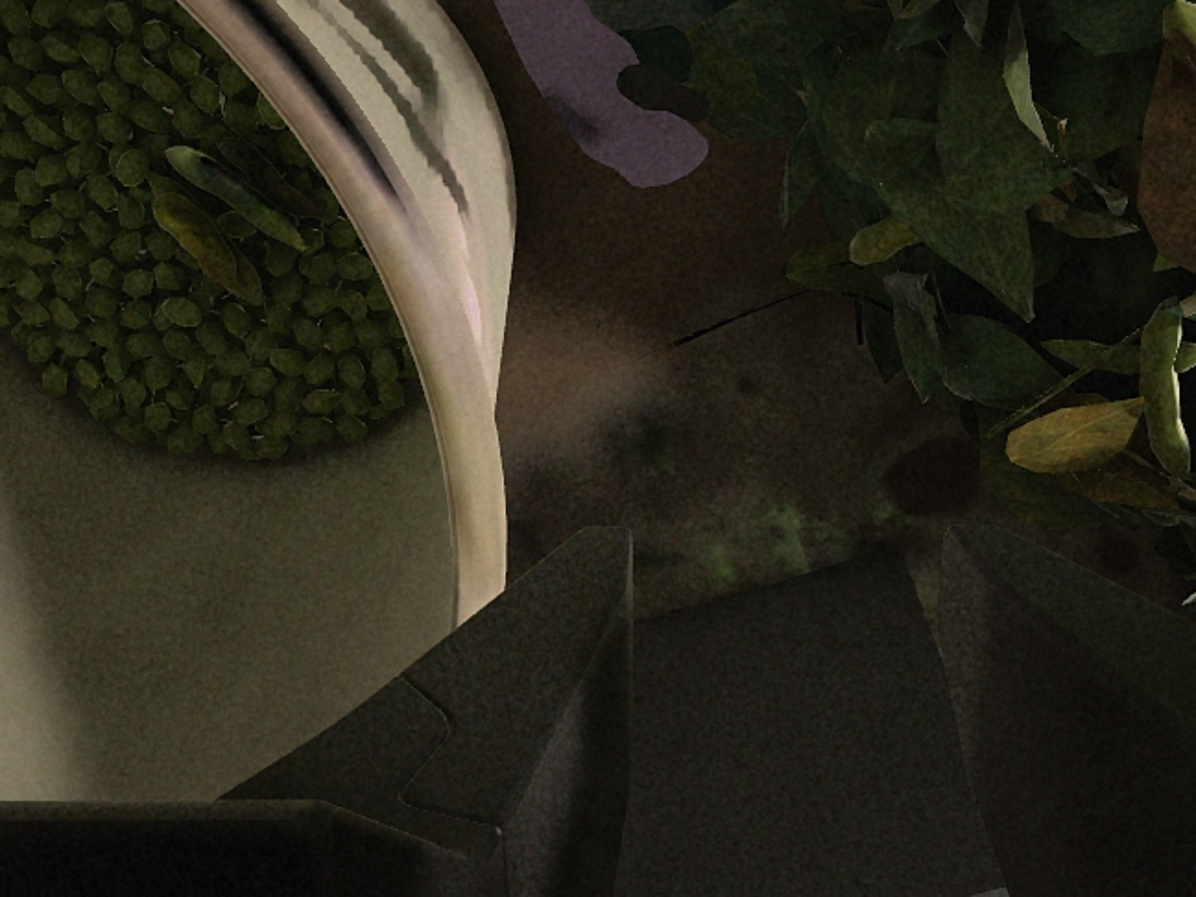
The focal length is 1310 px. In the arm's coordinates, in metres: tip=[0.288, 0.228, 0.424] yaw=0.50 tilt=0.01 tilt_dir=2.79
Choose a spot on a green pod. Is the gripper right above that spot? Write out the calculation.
Green pod: pixel (229, 146)
Spot straight below the gripper: (693, 77)
Gap right in the image: about -0.150 m
Gap up in the image: about -0.017 m
Image right, in the arm's axes = (cos(yaw), sin(yaw)) = (cos(0.50), sin(0.50)) = (0.878, 0.479)
Image up, in the arm's axes = (-sin(yaw), cos(yaw)) = (-0.479, 0.878)
Move = gap right * image right + gap up * image up = -0.150 * (0.878, 0.479) + (-0.017) * (-0.479, 0.878) = (-0.124, -0.087) m
Goal = tip + move = (0.288, 0.228) + (-0.124, -0.087) = (0.164, 0.141) m
Length of the move = sqrt((-0.124)^2 + (-0.087)^2) = 0.151 m
Lined up (within 0.02 m)? 0.151 >= 0.02, so no
